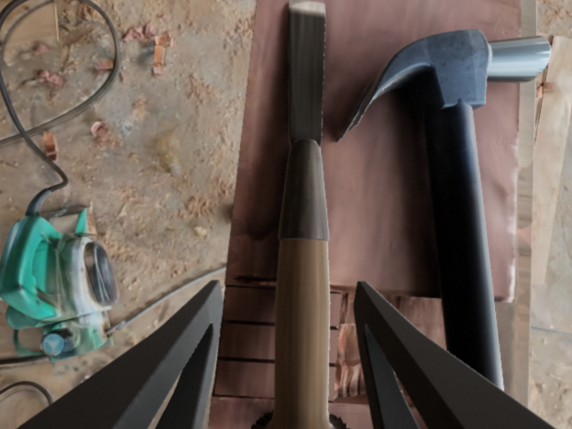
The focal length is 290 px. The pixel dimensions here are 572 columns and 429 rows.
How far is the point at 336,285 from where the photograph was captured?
0.163m

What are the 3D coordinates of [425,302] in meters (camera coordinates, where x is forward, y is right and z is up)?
(0.185, 0.090, -0.056)

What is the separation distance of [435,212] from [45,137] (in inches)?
28.34

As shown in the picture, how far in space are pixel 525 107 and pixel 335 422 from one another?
0.934ft

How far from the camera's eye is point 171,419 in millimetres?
82

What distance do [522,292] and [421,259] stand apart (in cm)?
13.1

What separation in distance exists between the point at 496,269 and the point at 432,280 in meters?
0.044

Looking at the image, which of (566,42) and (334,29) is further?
(566,42)

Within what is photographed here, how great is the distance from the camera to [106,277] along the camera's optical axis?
1.740 feet

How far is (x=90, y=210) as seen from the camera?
570mm

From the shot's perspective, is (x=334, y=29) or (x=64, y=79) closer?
(x=334, y=29)

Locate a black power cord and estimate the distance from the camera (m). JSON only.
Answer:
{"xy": [63, 116], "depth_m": 0.585}

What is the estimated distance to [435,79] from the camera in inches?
5.98

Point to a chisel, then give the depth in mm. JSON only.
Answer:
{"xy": [299, 304], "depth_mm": 129}

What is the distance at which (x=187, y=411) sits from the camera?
83mm

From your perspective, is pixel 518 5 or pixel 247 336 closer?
pixel 247 336

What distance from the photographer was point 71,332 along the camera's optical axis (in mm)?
499

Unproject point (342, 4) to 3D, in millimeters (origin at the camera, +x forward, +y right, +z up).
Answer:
(176, 35, 129)

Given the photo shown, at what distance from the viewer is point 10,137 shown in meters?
0.570
